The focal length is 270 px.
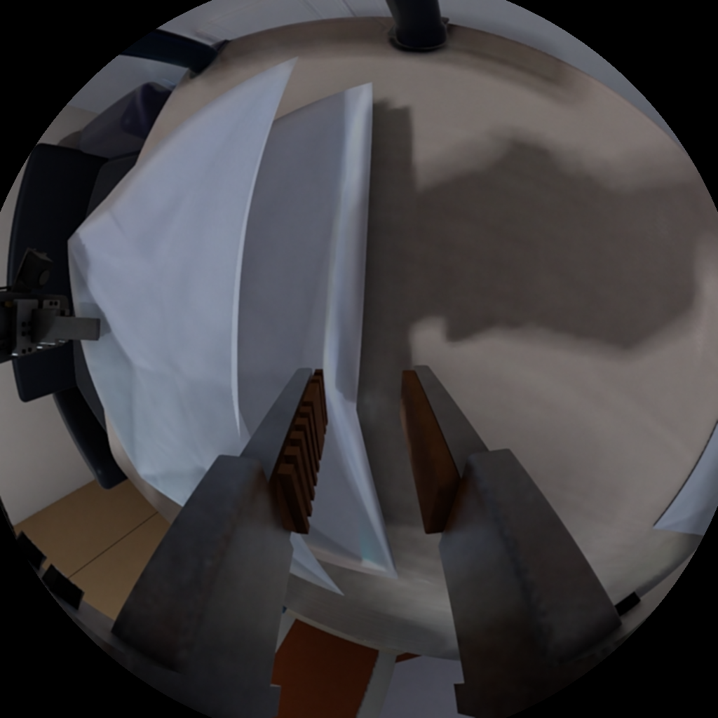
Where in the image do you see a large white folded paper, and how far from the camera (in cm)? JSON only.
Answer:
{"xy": [162, 413], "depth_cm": 13.6}

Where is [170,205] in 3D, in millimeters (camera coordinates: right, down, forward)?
(-73, -60, 73)

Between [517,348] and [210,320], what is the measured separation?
0.393 feet

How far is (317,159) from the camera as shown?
0.247ft

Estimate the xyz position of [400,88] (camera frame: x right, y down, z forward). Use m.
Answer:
(0.020, -0.130, 0.080)

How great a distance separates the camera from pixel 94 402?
0.798 m

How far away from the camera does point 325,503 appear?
113 mm

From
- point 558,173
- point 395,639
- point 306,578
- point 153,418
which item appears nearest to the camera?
point 558,173

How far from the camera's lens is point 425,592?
134 mm

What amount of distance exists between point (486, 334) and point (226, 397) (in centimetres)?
11.0

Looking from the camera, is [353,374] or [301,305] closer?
[353,374]

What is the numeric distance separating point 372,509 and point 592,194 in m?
0.164

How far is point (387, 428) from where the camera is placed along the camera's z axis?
0.116m

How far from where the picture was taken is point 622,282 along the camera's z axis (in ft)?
0.237

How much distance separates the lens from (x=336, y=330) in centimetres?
8.2

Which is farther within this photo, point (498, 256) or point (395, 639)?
point (395, 639)

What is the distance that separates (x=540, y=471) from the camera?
99mm

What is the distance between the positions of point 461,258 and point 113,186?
118.6 centimetres
